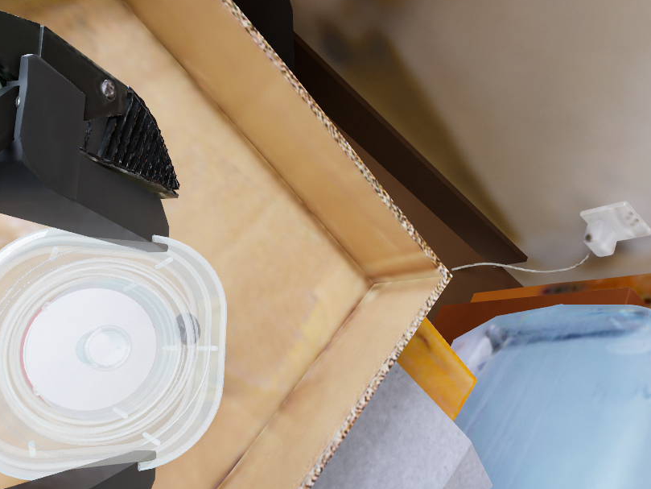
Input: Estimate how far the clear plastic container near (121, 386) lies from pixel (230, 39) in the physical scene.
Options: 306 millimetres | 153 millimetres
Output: 153 millimetres
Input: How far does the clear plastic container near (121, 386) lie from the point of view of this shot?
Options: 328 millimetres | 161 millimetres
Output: 161 millimetres
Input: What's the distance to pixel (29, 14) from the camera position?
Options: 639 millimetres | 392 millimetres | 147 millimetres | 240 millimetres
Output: 240 millimetres
